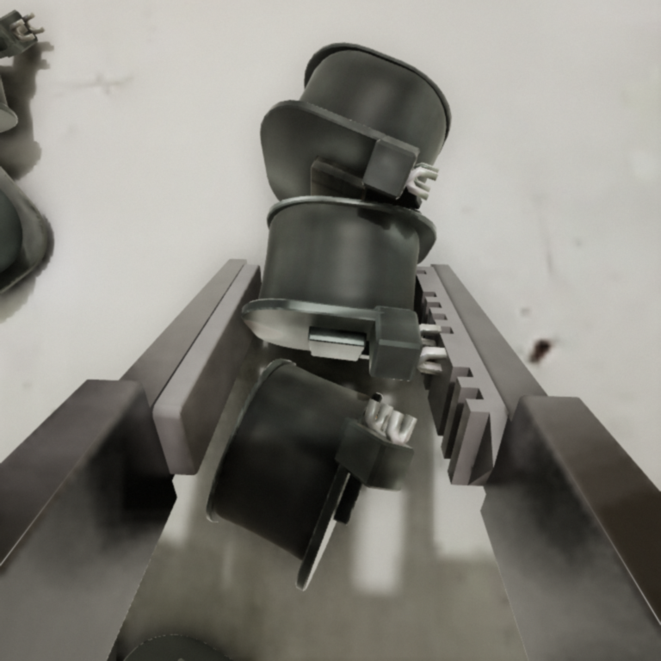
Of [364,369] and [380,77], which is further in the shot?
[364,369]

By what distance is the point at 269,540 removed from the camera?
0.202 feet

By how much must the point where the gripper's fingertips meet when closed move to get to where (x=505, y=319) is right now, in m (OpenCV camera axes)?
(0.039, 0.006, 0.007)

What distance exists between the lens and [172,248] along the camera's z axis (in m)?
0.091

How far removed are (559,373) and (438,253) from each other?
1.53 inches

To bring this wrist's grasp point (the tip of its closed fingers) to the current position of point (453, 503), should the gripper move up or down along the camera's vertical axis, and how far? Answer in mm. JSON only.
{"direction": "down", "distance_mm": 47}

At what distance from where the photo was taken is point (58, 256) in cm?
9.2

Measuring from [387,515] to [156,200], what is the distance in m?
0.092

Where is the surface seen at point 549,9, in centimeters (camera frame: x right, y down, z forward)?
(5.4, -7.8, 9.3)

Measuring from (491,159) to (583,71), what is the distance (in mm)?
31

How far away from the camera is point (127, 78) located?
94 millimetres

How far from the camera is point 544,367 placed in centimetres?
8.7

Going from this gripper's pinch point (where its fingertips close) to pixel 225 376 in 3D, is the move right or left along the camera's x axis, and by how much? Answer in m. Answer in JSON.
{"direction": "left", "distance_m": 0.017}

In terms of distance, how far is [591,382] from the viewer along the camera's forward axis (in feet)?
0.284

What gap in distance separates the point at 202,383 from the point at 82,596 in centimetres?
2.3

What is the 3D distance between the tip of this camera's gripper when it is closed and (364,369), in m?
0.020

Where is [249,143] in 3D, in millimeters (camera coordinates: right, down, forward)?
(-20, -45, 93)

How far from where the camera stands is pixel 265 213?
9.1cm

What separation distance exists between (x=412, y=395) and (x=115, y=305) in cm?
7.3

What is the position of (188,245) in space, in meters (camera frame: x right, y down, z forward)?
(-0.034, -0.020, 0.091)

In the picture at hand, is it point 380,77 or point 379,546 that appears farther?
point 379,546

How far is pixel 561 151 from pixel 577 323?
41 millimetres

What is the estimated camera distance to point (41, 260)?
9.2 centimetres

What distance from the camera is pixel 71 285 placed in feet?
0.298
